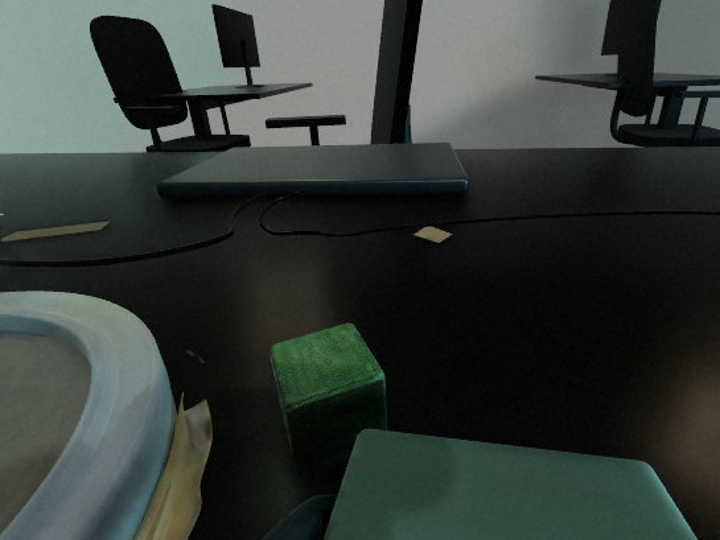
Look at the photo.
**Roughly how far is the laptop at (338, 174) from the green block at (350, 384) in the actual scene? Report lengths in cm. Round it. Write numbers in words.**
twenty-eight centimetres

**Range to the green block at (350, 384)? Report lengths in cm. Round it. Write numbers in words.**
eleven centimetres

**Looking from the camera, how much further away is point (139, 161) than point (630, 322)? Report lengths in cm. Round it. Write numbers in words.**
thirty-eight centimetres

